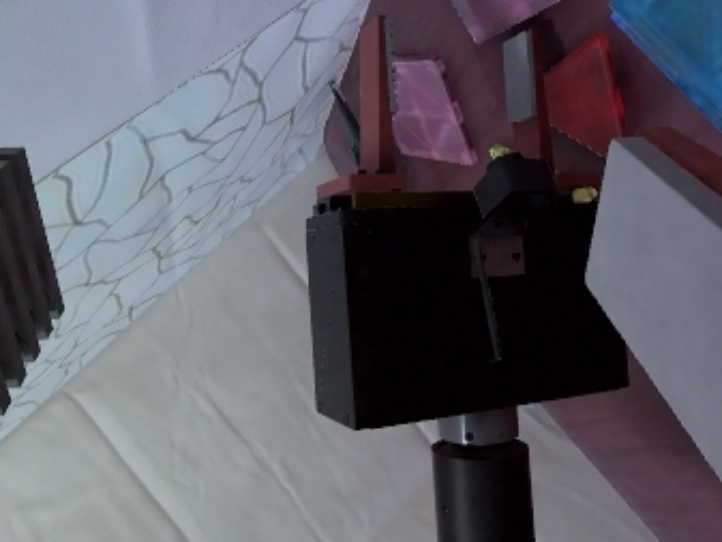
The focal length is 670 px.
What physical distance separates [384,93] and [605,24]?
0.107 m

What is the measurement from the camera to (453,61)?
39.7 cm

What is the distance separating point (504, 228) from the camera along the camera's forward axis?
28.3 cm

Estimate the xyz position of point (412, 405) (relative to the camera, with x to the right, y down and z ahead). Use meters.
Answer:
(0.020, 0.054, 0.274)

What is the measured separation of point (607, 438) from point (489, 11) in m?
0.358

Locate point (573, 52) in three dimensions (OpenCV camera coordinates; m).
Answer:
(0.099, -0.103, 0.318)

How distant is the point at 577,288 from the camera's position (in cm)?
30.9

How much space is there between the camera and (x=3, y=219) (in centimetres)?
6.2

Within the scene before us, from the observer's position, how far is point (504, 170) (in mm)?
263

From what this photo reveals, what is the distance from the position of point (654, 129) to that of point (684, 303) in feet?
0.071

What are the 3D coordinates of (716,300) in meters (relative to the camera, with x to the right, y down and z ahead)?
(0.028, 0.002, 0.054)

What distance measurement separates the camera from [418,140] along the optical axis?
0.467 meters

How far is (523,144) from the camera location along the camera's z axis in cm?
32.8

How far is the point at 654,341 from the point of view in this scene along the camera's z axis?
0.065 metres

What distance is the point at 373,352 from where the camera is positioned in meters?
0.267
